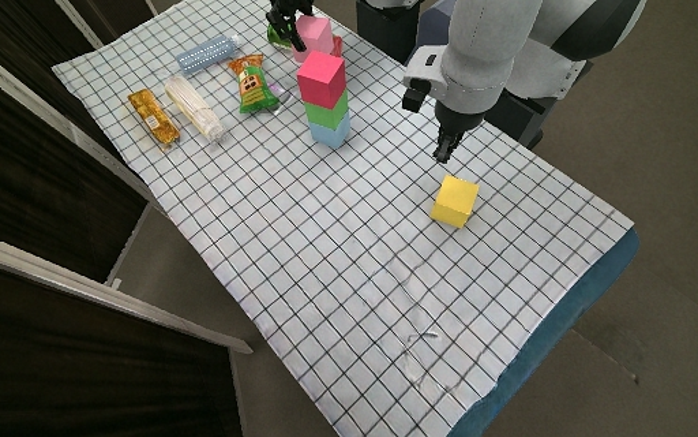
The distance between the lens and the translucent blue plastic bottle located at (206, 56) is 958 millimetres.
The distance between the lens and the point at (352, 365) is 641 millimetres.
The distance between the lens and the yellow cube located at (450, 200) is 693 millimetres.
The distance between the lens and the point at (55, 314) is 491 millimetres.
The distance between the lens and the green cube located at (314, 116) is 774 millimetres.
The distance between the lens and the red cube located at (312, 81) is 670 millimetres.
